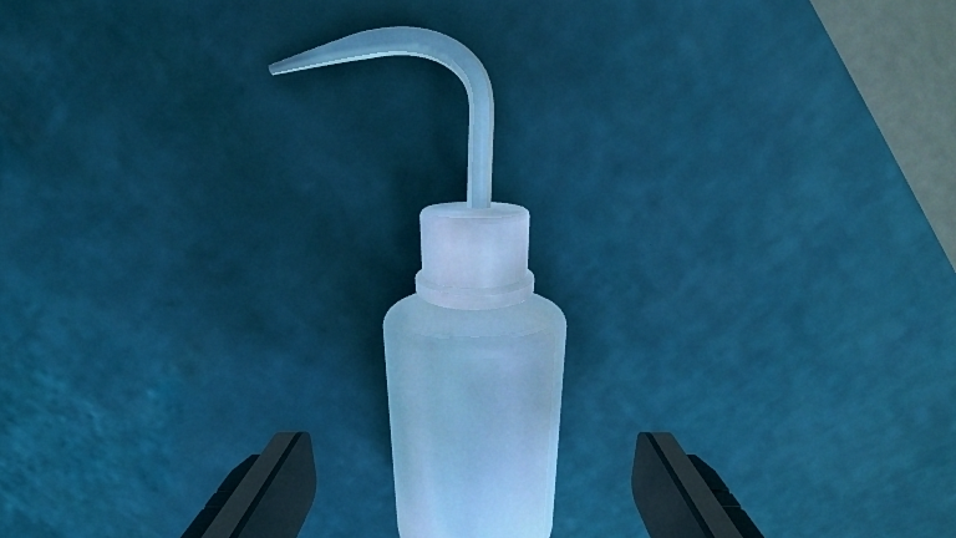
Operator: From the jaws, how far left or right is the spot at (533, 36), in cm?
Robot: right: 1.7
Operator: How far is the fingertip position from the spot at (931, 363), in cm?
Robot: 17.5
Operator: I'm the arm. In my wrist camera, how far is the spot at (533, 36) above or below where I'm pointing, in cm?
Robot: up: 11.0
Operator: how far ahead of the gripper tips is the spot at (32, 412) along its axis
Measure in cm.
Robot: 3.9
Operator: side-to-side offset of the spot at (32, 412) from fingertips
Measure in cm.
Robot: left: 17.1
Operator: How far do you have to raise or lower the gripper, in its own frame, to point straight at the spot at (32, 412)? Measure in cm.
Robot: down: 1.9
